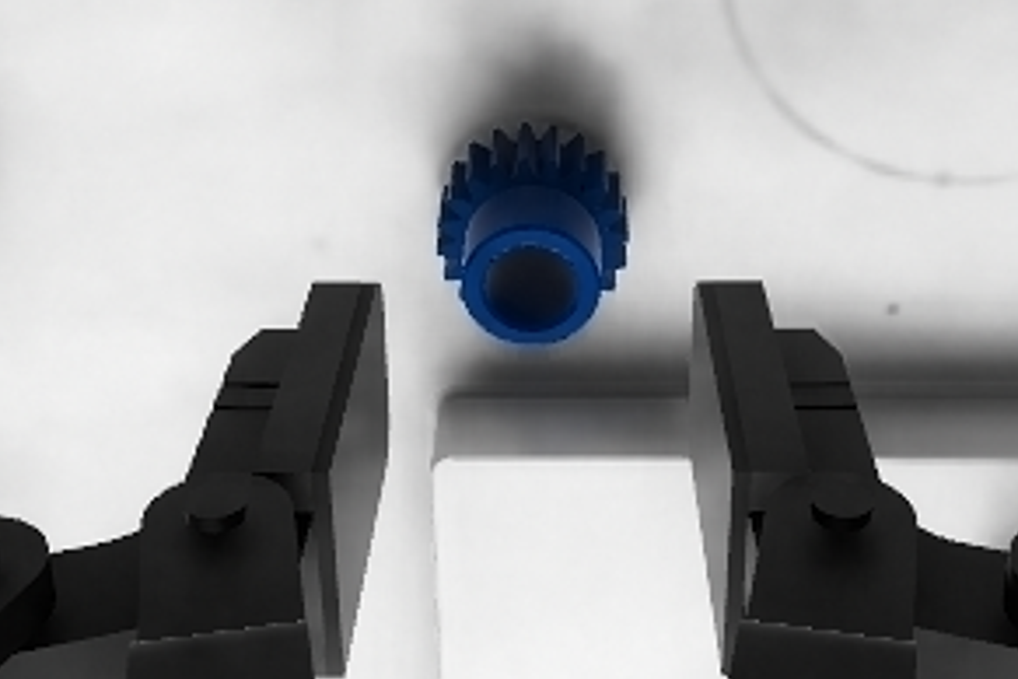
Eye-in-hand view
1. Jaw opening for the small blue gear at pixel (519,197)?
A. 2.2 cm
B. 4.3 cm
A. 2.2 cm
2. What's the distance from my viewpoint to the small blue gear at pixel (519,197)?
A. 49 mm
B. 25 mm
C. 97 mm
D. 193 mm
D. 193 mm
